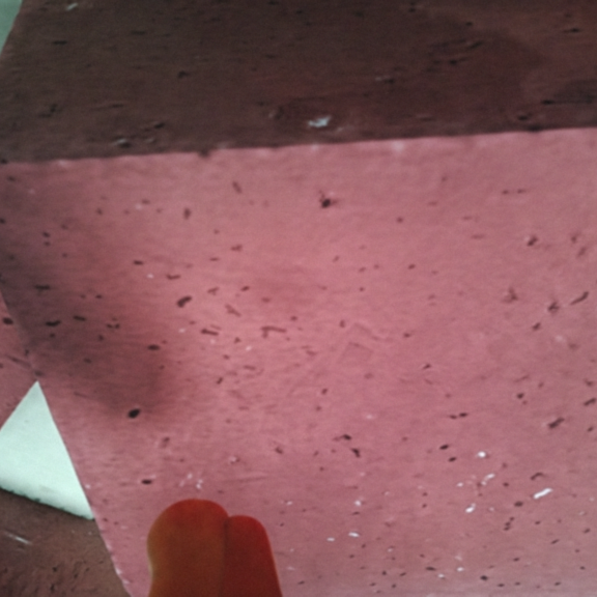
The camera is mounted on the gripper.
> Which way should the end effector shift to line up with pixel <490, 590>, left or right?
Right.
> How far sideways must you move the gripper to be aligned with pixel <556, 409>, in cm? Round it.
Right: 5 cm.
> Shift needed to aim at pixel <188, 393>, excluding any forward motion, in cm? Round it.
Left: 1 cm / up: 2 cm.
> Does the TCP fall short of pixel <556, 409> after 4 cm along its heading? (yes/no)
No.
> For the tool to point directly at pixel <490, 590>, does it move up or down in the camera picture?
Down.
> Say the depth of pixel <188, 393>. Measure in cm. Round it.
12 cm.
